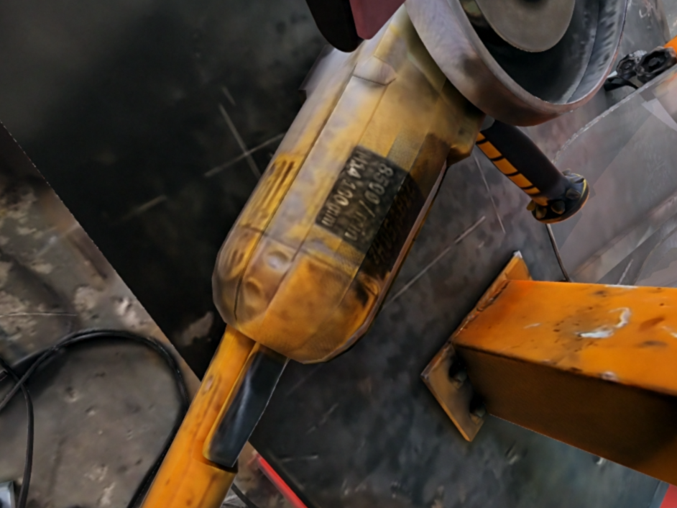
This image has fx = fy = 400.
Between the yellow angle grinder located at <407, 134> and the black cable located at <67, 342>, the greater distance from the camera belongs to the black cable.
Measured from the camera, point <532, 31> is 249 mm away.
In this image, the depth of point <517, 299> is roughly 377 mm.
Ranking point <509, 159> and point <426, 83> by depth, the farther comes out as point <509, 159>.
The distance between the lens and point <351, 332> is 221 mm.
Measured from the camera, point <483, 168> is 414 mm away.
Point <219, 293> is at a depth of 221 mm.
